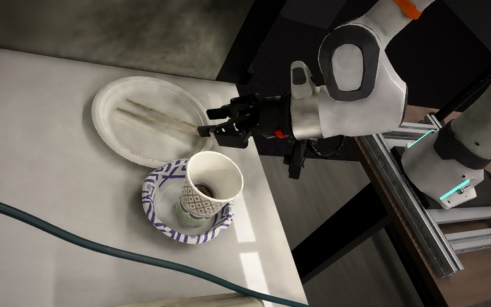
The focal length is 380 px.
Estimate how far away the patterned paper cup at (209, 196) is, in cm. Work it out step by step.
Physical span ~ 12.3 cm
Edges: (202, 225), (220, 153)
Span in pixels = sqrt((220 - 202)**2 + (225 - 153)**2) = 74 px
Depth = focal length * physical span / span in pixels = 380 * 12.3 / 74 = 63.2 cm
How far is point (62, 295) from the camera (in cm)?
48.5
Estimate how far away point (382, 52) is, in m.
0.562
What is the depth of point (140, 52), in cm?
76.6
